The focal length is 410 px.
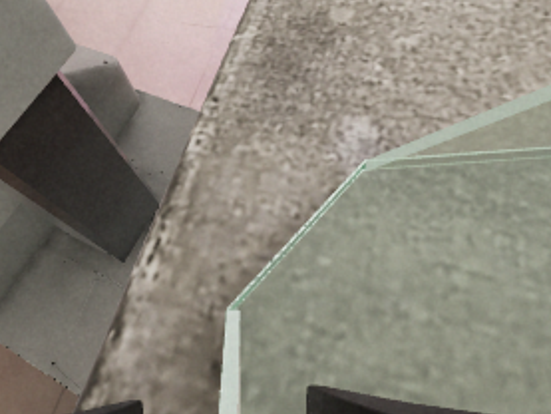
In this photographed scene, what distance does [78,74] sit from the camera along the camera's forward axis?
24.19 inches

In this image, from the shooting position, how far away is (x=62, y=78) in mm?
393

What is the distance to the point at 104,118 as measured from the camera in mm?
686

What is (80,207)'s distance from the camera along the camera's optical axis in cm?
49.7

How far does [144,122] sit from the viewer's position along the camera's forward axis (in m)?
0.753

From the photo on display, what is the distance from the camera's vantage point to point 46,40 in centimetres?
33.6

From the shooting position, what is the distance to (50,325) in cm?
61.8

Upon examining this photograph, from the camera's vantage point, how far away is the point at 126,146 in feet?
2.409

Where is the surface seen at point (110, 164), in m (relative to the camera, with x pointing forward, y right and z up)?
(0.518, -0.226, 0.064)

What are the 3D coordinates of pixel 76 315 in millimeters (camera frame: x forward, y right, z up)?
(622, -317, -159)

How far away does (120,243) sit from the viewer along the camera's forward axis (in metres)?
0.619
